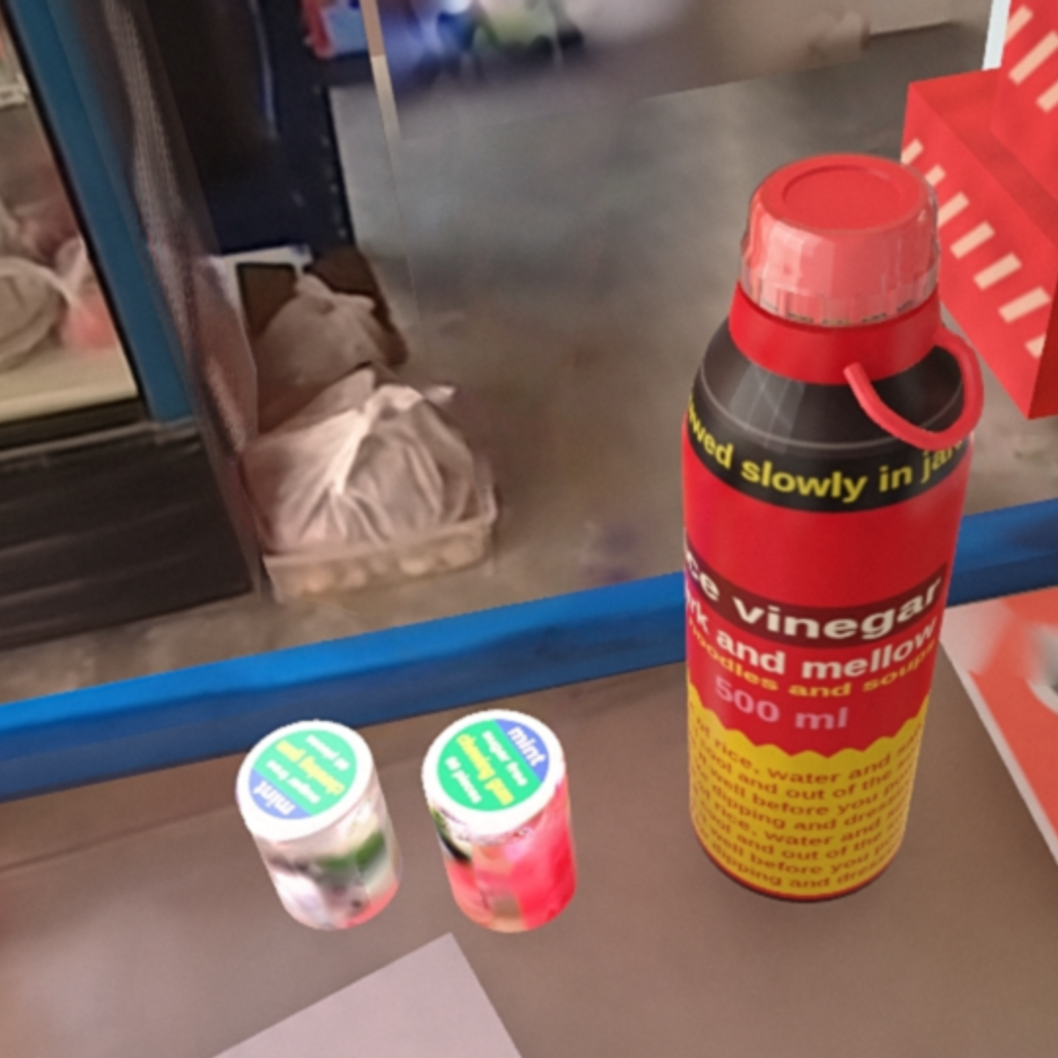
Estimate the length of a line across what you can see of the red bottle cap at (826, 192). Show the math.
Physical span ≈ 3.7 cm
Opposite edges: (768, 192), (918, 192)
Span in the image = 918 - 768 = 150 px
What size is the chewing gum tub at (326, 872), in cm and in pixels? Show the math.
Physical span ≈ 8.3 cm
Opposite edges: (287, 726), (353, 926)
Span in the image = √((353 - 287)² + (926 - 726)²) = 211 px
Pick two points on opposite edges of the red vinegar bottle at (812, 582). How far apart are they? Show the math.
Physical span ≈ 8.0 cm
Opposite edges: (684, 559), (944, 607)
Span in the image = √((944 - 684)² + (607 - 559)²) = 264 px
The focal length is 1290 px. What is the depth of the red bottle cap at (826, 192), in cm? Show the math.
Distance from the camera = focal length × physical span / span in the image = 1290 × 3.7 / 150 = 31.8 cm
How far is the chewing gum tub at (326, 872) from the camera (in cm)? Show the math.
Distance from the camera = focal length × physical span / span in the image = 1290 × 8.3 / 211 = 50.7 cm
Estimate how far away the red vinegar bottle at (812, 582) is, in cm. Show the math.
Distance from the camera = focal length × physical span / span in the image = 1290 × 8.0 / 264 = 39.1 cm
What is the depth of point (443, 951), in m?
0.493
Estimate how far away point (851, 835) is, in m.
0.460
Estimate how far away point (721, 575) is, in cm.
38.9
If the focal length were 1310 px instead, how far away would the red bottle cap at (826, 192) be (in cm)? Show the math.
Distance from the camera = focal length × physical span / span in the image = 1310 × 3.7 / 150 = 32.3 cm
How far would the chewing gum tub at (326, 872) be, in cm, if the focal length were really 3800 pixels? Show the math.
Distance from the camera = focal length × physical span / span in the image = 3800 × 8.3 / 211 = 149.5 cm
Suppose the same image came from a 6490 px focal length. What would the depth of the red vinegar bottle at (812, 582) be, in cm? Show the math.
Distance from the camera = focal length × physical span / span in the image = 6490 × 8.0 / 264 = 196.7 cm
